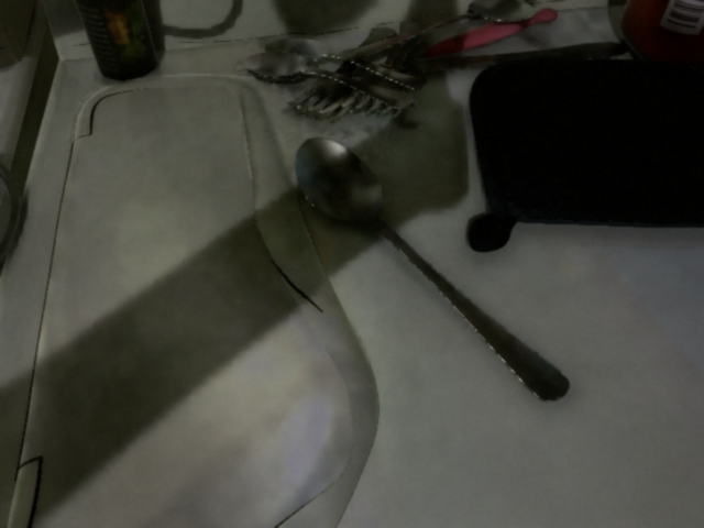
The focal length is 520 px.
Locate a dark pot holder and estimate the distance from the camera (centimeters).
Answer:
(620, 118), 31.6 centimeters

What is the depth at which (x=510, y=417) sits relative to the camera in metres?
0.206

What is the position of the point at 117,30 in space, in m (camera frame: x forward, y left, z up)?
(0.340, 0.154, 0.153)

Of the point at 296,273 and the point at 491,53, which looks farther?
the point at 491,53

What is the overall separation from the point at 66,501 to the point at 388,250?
0.170m

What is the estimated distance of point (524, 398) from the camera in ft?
0.691

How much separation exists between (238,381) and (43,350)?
8.9cm

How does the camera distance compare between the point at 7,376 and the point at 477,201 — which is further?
the point at 477,201

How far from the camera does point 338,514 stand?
17.6cm

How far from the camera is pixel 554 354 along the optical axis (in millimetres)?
224

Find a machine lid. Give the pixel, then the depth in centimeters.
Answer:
[180, 342], 21.3 centimeters

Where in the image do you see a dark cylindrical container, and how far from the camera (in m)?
(133, 53), 0.355 m

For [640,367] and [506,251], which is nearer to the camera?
[640,367]

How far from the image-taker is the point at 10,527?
0.174 m

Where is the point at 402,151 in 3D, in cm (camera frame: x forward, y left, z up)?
(32.0, -3.1, 7.0)

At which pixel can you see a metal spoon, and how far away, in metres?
(334, 182), 0.288 metres

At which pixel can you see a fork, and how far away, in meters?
(336,88), 0.347 meters

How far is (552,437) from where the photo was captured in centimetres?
20.0

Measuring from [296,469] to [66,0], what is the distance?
37.6 centimetres

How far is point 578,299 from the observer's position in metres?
0.244

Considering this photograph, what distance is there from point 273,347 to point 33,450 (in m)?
0.094

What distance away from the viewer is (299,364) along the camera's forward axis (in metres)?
0.199
